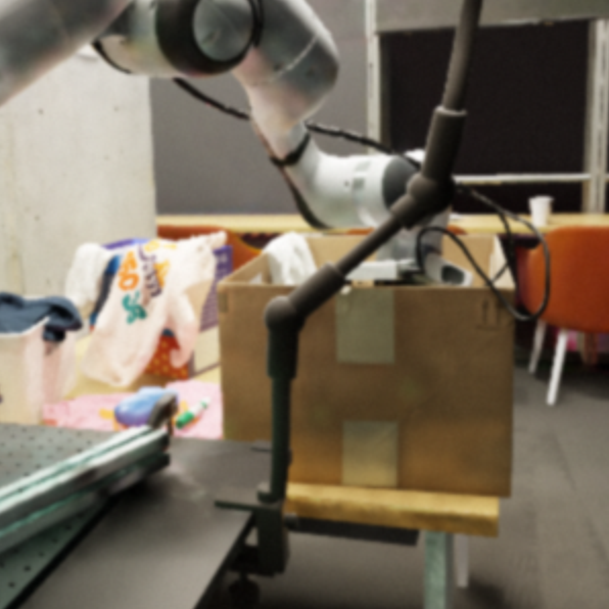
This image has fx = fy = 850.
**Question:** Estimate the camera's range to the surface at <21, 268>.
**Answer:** That's 1.65 m.

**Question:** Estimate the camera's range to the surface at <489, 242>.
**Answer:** That's 1.46 m.

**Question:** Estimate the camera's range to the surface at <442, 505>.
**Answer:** That's 1.05 m.

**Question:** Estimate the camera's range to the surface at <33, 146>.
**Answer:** That's 1.68 m.

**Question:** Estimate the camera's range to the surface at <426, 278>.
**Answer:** That's 1.14 m.

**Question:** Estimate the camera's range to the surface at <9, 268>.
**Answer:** That's 1.64 m.

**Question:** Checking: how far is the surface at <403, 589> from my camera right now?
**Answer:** The surface at <403, 589> sits about 2.29 m away.

